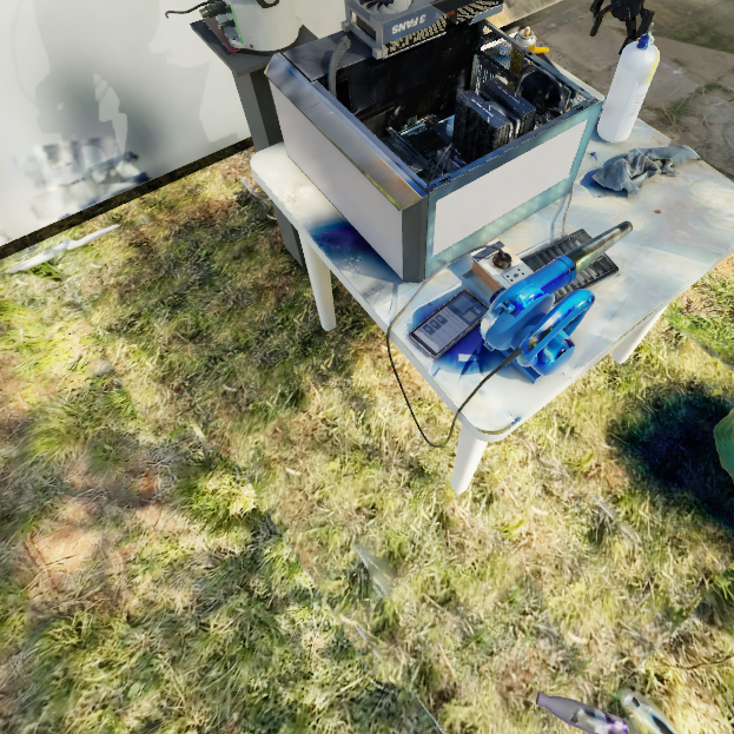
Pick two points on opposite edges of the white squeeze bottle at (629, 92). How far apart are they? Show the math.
True span: about 8.0 cm
Endpoints: (611, 85), (644, 98)
Span in pixels = sqrt((644 - 611)^2 + (98 - 85)^2) = 35 px
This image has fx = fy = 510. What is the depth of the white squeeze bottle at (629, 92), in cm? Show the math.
Distance from the camera = focal length * true span / span in pixels = 510 * 8.0 / 35 = 116.6 cm
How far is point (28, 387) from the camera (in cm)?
168.8
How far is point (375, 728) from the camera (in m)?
1.260
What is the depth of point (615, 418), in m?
1.660
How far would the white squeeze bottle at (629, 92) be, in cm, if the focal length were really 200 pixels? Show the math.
Distance from the camera = focal length * true span / span in pixels = 200 * 8.0 / 35 = 45.7 cm
